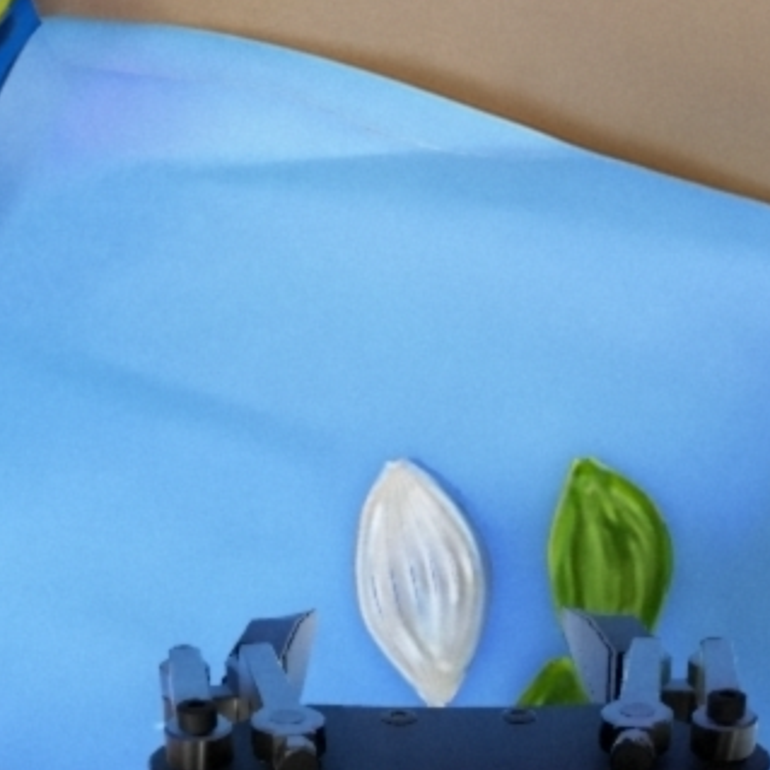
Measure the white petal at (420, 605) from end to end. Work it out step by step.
Real size ~ 6.9 cm
Edge pixels: (413, 690), (432, 477)
Apparent size = sqrt((432 - 413)**2 + (690 - 477)**2) = 214 px
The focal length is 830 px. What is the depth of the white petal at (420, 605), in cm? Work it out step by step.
Distance from the camera = focal length * real size / apparent size = 830 * 6.9 / 214 = 26.8 cm
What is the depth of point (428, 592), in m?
0.255
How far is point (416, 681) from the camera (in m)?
0.245
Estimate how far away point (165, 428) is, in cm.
28.4
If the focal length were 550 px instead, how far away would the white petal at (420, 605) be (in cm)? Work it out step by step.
Distance from the camera = focal length * real size / apparent size = 550 * 6.9 / 214 = 17.7 cm
